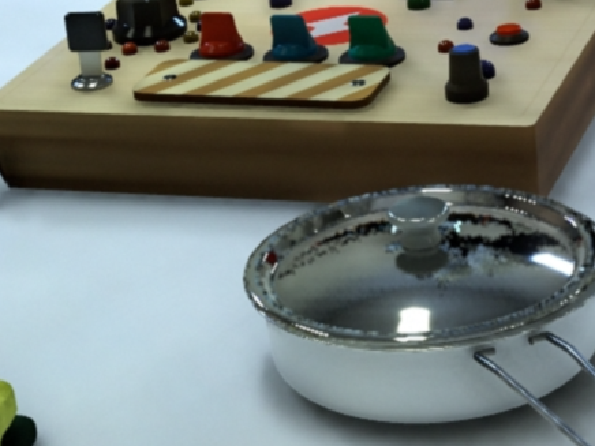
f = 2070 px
Q1. Tell me: the lid seen at (x=363, y=261) or the wooden switch board toy seen at (x=485, y=70), which is nearer the camera?
A1. lid

Q2. Determine whether the spot at pixel (x=287, y=207) is positioned farther from the camera than the small silver pan seen at (x=330, y=364).
A2. Yes

Q3. How much farther from the viewer is the spot at pixel (x=11, y=273) than the spot at pixel (x=363, y=336)? Report lengths in cm. Leave out the unit.
A3. 13

Q4. Tell me the distance between the camera and the spot at pixel (x=375, y=119). Report lengths in cm. Leave out the unit.
A4. 65

Q5. What depth does the camera see the spot at pixel (x=299, y=313) at? Report lengths in cm. Leave out the unit.
A5. 54

Q6. How far away from the viewer does the spot at pixel (x=115, y=344) sit? Report lengths in cm. Leave out the unit.
A6. 59

Q7. Checking: how far is the spot at pixel (x=201, y=445) from my camera right now? Report lengths in cm. Leave out the unit.
A7. 54

Q8. What's the distance between the spot at pixel (x=299, y=313) and the wooden switch board toy seen at (x=485, y=70)? Report lengths in cm. Leave out the unit.
A8. 16

